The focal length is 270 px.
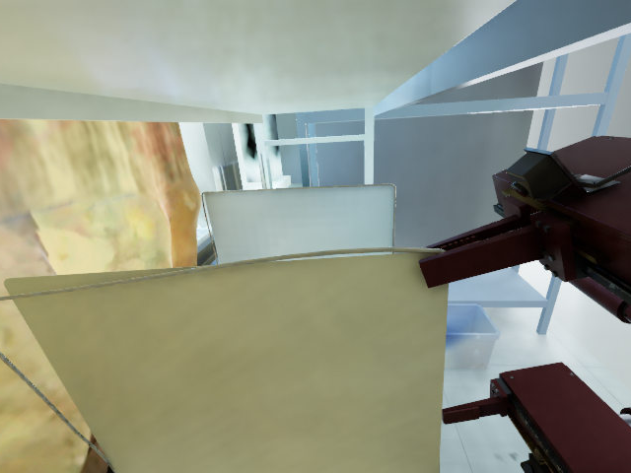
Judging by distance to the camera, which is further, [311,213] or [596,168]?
[311,213]

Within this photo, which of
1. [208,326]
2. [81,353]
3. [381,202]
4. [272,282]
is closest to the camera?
[272,282]

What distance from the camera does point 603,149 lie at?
0.636 ft

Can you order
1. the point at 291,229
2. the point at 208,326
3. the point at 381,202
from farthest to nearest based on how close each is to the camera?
the point at 291,229 → the point at 381,202 → the point at 208,326

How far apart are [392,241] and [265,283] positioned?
394mm

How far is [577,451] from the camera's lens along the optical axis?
0.262 meters

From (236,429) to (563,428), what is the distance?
34.8 cm

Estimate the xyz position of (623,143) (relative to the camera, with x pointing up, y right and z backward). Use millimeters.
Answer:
(67, 222, -189)

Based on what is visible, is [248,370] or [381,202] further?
[381,202]

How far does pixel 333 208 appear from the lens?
556 mm

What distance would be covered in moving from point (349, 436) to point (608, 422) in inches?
10.81

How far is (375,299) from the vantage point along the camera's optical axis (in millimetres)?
217

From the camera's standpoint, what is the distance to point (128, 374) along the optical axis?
283 millimetres

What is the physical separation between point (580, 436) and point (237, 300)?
37.4 centimetres

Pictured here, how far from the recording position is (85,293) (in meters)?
0.251

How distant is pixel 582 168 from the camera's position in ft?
0.606

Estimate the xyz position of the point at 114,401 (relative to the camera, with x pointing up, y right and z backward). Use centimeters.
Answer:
(-17.6, -21.2, -30.1)

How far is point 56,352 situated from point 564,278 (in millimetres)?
433

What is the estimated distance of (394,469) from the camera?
0.288 metres

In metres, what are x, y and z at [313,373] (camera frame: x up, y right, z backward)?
(-0.127, -0.001, -0.253)

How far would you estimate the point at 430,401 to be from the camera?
0.248m

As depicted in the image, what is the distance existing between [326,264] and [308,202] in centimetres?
35.8

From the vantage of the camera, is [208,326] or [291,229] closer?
[208,326]
